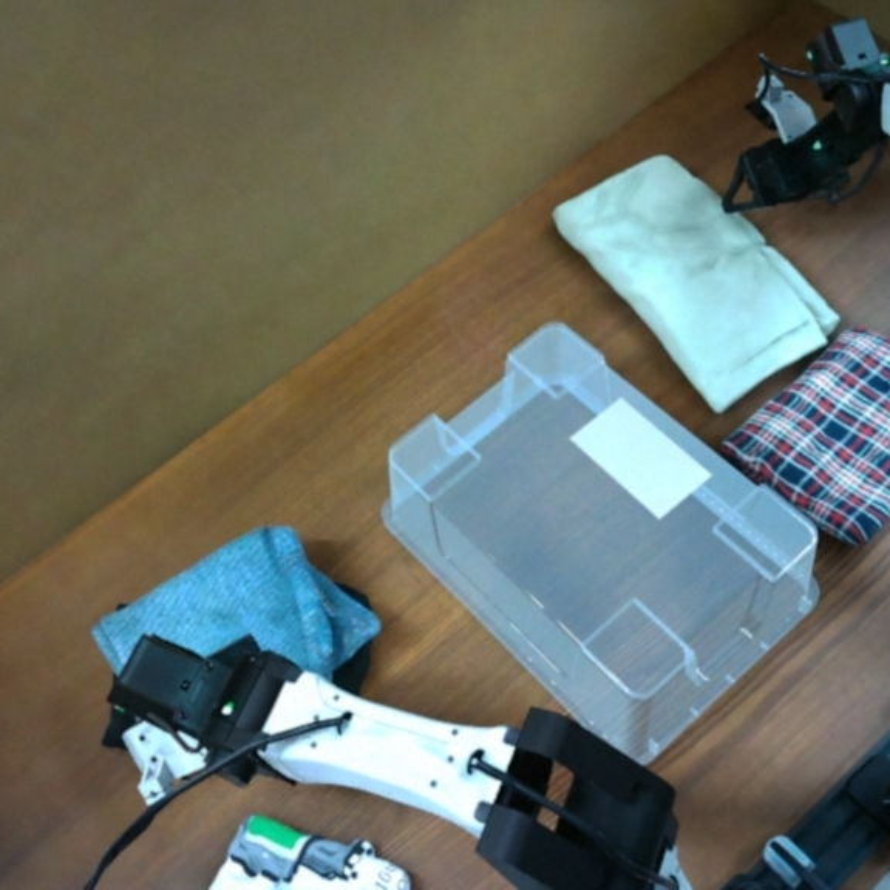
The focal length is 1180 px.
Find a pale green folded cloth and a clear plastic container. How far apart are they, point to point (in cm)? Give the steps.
Pale green folded cloth: pixel (642, 251), depth ≈ 140.1 cm
Clear plastic container: pixel (660, 620), depth ≈ 106.3 cm
Gap in the image plane ≈ 39.2 cm
Depth gap = 140.1 - 106.3 = 33.8 cm
Straight-line distance = √(gap in the image plane² + depth gap²) = √(39.2² + 33.8²) = 51.8 cm
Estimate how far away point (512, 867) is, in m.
0.644
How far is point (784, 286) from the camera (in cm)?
134.2
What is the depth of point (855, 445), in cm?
123.5
